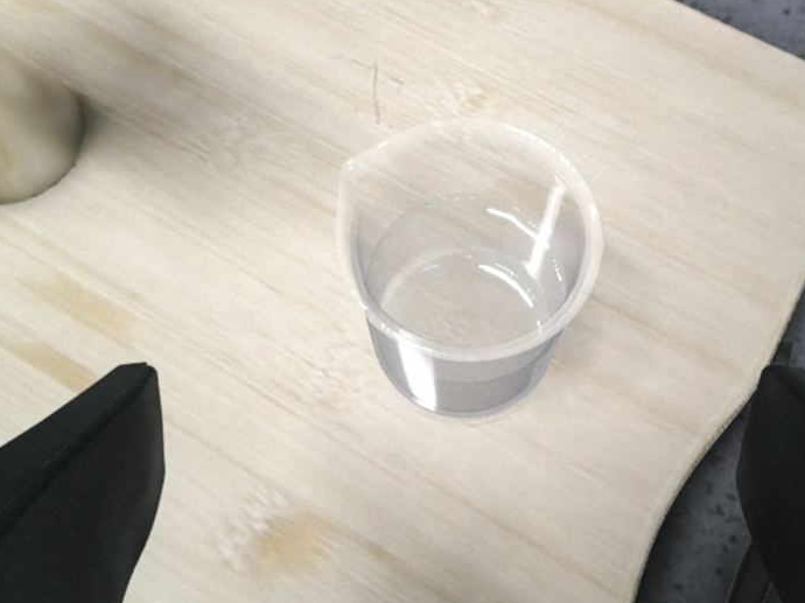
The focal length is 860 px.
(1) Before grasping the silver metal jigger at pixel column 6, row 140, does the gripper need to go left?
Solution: yes
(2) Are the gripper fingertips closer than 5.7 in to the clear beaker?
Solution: yes
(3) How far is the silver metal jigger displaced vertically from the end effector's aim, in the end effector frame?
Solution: Should be 0.4 in up.
